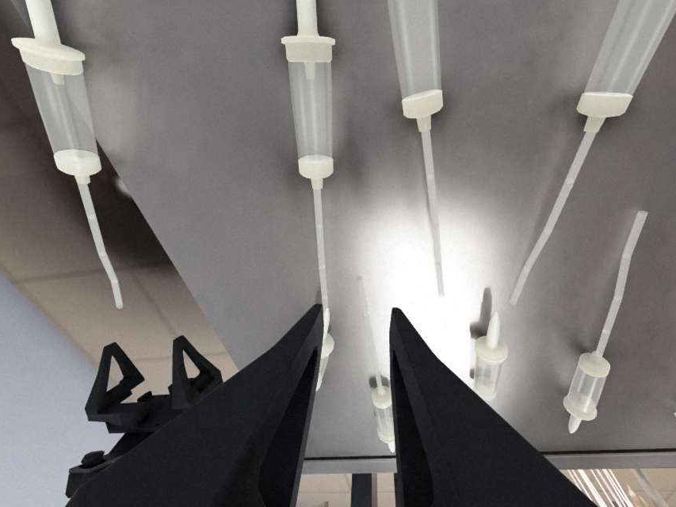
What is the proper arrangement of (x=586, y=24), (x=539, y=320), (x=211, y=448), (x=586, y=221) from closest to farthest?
(x=211, y=448), (x=586, y=24), (x=586, y=221), (x=539, y=320)

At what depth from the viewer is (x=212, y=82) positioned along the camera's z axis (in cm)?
11.2

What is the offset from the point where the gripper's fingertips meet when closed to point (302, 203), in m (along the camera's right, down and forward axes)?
(-0.024, -0.049, 0.026)

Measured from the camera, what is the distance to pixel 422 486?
7.5 cm

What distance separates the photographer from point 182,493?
0.124ft

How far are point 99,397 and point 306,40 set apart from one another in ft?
1.516

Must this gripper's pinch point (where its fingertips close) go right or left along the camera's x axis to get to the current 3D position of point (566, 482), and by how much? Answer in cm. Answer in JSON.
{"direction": "right", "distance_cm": 2.5}

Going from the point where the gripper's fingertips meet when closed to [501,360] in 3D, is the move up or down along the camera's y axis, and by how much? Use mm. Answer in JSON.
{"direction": "down", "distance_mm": 35}

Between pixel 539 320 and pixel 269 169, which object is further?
pixel 539 320

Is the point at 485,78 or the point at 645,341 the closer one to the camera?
the point at 485,78

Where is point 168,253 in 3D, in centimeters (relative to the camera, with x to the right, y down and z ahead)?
(-9.1, 0.0, 15.8)

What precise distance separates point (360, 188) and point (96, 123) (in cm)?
11.6

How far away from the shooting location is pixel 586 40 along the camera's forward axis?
0.301ft

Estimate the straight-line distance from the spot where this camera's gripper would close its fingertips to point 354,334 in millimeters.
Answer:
74

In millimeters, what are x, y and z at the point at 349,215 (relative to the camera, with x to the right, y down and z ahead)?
(6, -19, 135)

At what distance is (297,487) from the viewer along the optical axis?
0.082 m

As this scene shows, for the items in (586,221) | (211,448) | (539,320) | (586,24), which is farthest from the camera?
(539,320)

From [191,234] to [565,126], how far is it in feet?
0.576

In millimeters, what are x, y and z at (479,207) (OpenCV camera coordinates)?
(66, -22, 126)

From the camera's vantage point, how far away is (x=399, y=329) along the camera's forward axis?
0.084m

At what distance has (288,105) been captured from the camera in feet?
0.371

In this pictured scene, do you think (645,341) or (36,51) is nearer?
(36,51)

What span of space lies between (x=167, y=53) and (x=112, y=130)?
0.043 m

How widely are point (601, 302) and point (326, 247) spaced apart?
153mm

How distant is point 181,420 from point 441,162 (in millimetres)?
120

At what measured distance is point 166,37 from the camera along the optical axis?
0.347 feet

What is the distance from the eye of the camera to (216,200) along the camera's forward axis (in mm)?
138
